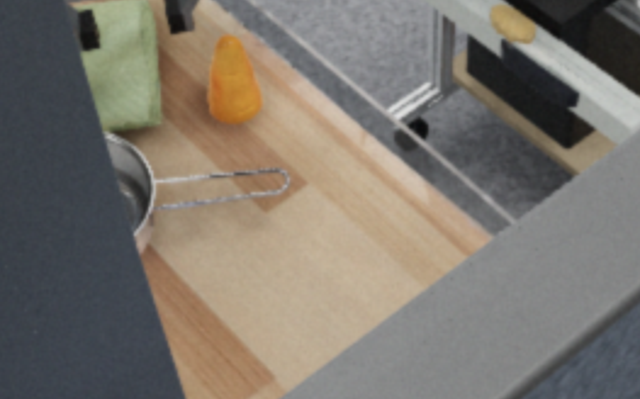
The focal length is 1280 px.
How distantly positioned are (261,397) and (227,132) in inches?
6.90

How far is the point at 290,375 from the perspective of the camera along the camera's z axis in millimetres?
637

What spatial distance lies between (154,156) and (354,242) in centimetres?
12.9

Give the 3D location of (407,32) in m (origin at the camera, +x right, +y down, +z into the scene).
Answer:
(0.110, -0.209, 1.620)

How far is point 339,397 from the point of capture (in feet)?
1.188

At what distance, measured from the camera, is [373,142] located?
2.386 ft

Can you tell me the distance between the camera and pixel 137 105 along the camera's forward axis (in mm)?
743

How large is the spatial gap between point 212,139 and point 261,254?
8.7 cm

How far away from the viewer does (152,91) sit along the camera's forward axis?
2.469 ft

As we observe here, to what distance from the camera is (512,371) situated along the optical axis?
364 mm

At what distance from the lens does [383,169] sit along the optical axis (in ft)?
2.345

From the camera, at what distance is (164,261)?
684 mm

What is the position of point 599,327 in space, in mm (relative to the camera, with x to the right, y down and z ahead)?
(82, 37, 374)
